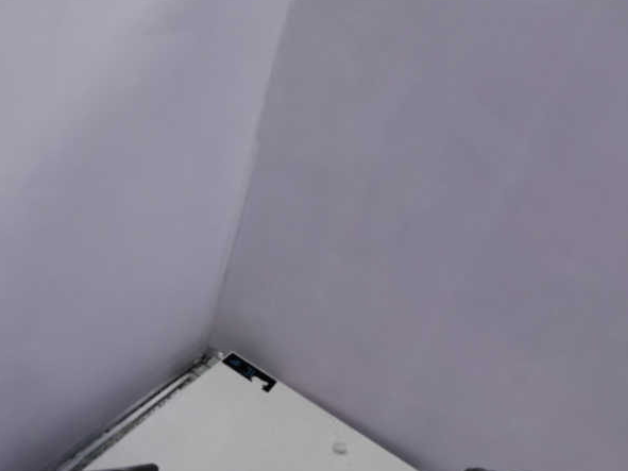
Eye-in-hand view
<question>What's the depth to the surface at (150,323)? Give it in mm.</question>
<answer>487 millimeters.</answer>
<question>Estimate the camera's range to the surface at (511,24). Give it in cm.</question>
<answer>Somewhere near 37.7 centimeters.</answer>
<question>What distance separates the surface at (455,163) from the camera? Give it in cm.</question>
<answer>The depth is 43.0 centimeters.</answer>
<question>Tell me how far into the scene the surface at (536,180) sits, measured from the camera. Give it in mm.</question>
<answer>The camera is 396 millimeters from the surface at (536,180).</answer>
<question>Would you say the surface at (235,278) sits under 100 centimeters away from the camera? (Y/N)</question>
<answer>Y</answer>
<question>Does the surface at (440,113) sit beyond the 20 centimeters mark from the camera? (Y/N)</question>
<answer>Y</answer>
